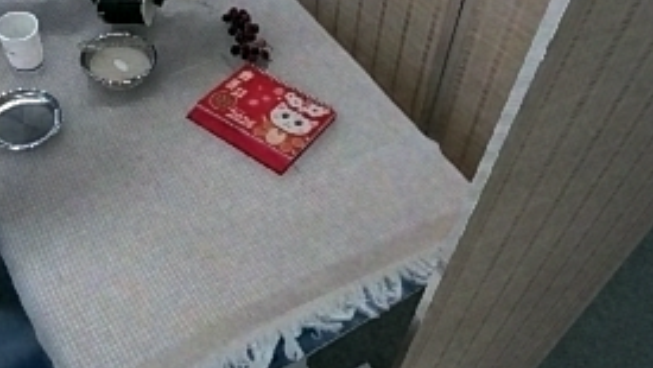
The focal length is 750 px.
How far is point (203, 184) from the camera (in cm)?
124.3
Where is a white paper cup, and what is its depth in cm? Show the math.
Position in the image: (22, 34)
Edges: (13, 11), (25, 73)
Size in the image = √((25 − 13)² + (73 − 11)²) = 63 px
Physical size ≈ 10.6 cm
Depth = focal length × physical size ÷ size in the image = 750 × 10.6 ÷ 63 = 126.2 cm
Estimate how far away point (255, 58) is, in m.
1.40
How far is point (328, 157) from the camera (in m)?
1.29
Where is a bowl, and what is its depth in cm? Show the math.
Position in the image: (146, 55)
Edges: (83, 71), (153, 65)
Size in the image = √((153 − 83)² + (71 − 65)²) = 70 px
Physical size ≈ 12.3 cm
Depth = focal length × physical size ÷ size in the image = 750 × 12.3 ÷ 70 = 131.8 cm
